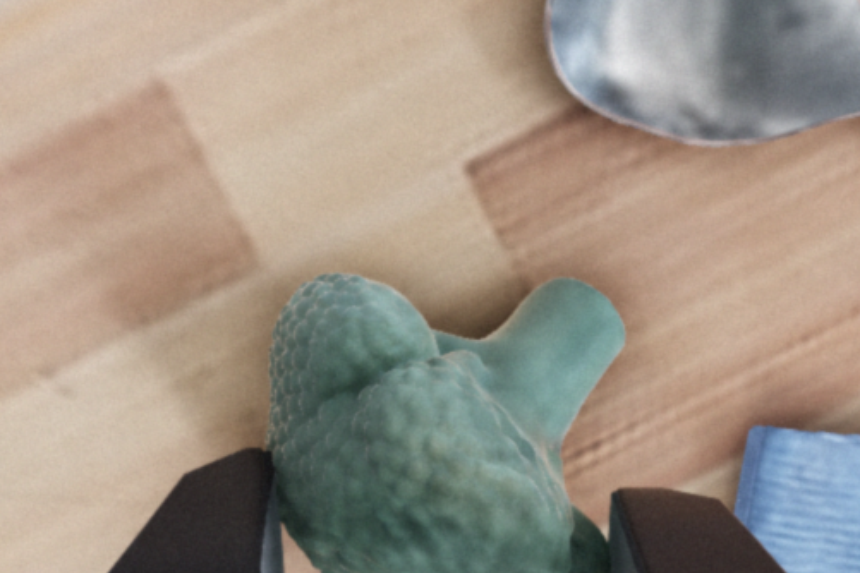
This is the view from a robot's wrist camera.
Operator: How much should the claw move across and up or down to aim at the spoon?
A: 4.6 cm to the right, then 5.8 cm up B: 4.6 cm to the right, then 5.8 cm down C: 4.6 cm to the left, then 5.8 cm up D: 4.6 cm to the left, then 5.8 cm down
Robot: A: 4.6 cm to the right, then 5.8 cm up
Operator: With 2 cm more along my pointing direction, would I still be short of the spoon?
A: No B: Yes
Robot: B: Yes
